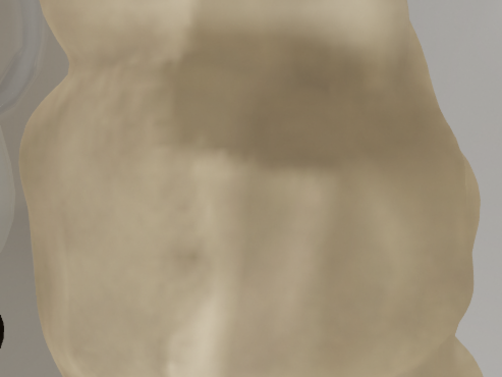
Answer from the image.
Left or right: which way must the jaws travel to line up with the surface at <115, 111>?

Left

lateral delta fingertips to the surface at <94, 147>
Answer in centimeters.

2.3 cm to the left

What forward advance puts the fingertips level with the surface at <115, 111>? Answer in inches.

~0.3 in

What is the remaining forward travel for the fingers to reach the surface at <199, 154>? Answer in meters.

~0.005 m

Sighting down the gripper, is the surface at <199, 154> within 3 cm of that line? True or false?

True

